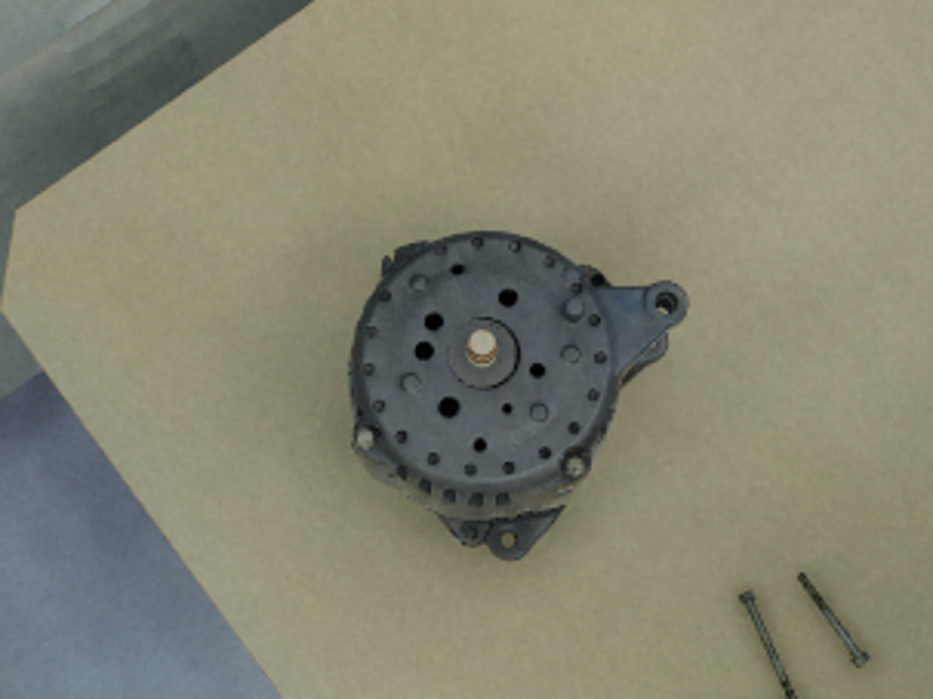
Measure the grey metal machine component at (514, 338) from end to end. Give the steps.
True span ≈ 13.4 cm
Endpoints: (462, 507), (544, 243)
Span in pixels = √((544 - 462)² + (507 - 243)²) = 276 px
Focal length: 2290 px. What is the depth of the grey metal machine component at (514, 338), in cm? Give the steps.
Depth = focal length · true span / span in pixels = 2290 · 13.4 / 276 = 111.2 cm
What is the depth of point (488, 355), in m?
1.081
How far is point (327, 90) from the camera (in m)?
1.286
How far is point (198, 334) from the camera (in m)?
1.243
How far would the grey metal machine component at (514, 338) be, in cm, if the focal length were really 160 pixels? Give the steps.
Depth = focal length · true span / span in pixels = 160 · 13.4 / 276 = 7.8 cm
